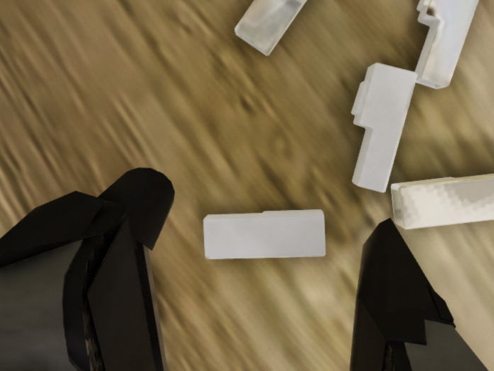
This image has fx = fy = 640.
What is the lateral distance, with direction, from the gripper tips to the connector at 428,196? (in cm) right by 3.3
If the end effector travels 2.3 centimetres straight along where it's pointed, does it stop short of the connector at 428,196? No.
Left or right of the claw is the spot at pixel 482,200? right
